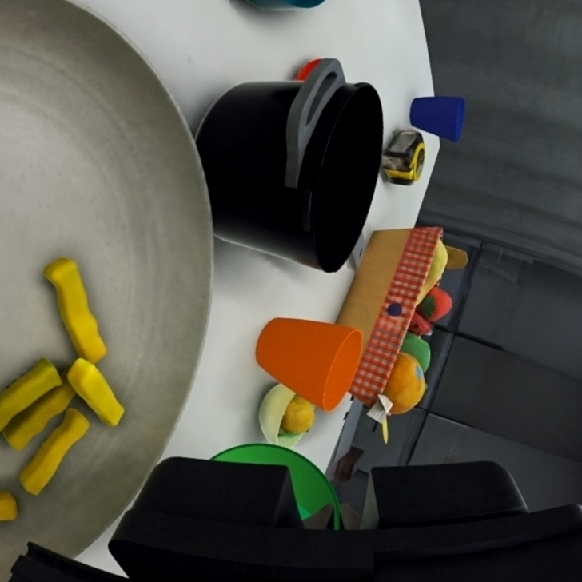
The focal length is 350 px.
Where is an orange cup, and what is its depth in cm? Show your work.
Position in the image: (312, 344)
Edge pixels: (294, 392), (318, 321)
Size in pixels = sqrt((318 - 294)**2 + (392 - 321)**2) = 75 px
Actual size ~ 6.5 cm
Distance from the camera = focal length * actual size / size in pixels = 350 * 6.5 / 75 = 30.3 cm
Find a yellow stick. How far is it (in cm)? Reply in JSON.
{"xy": [89, 344], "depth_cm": 13.9}
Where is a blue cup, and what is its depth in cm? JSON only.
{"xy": [431, 120], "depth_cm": 46.4}
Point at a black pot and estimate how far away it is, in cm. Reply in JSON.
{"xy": [296, 165], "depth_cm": 13.8}
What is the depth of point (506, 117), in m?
0.874
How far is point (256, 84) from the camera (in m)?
0.156
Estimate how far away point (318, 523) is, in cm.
9.5
